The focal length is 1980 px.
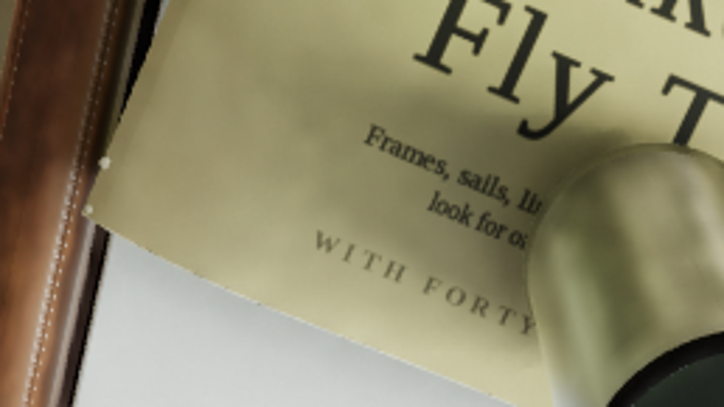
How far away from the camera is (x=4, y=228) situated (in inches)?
11.31

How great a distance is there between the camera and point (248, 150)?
0.860 ft

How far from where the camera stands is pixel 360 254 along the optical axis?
26.4cm

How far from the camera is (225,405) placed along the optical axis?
30.7 cm

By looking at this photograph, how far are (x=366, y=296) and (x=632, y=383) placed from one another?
0.08 m

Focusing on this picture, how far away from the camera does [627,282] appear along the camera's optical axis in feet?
0.69

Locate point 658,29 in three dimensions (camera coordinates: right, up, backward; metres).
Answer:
(0.038, 0.022, -0.255)

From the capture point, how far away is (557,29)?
0.837 ft

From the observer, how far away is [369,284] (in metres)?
0.27

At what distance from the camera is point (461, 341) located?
0.876 ft

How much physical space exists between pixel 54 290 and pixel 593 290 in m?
0.10

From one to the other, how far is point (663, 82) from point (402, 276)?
0.141 feet

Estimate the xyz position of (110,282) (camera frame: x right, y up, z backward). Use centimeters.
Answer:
(-3.8, -1.2, -30.3)

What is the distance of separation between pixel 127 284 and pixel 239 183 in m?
0.05

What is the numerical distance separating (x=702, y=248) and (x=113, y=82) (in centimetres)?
10.6

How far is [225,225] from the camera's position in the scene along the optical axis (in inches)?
10.41

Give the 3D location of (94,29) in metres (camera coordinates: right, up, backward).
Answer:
(-0.038, 0.024, -0.281)
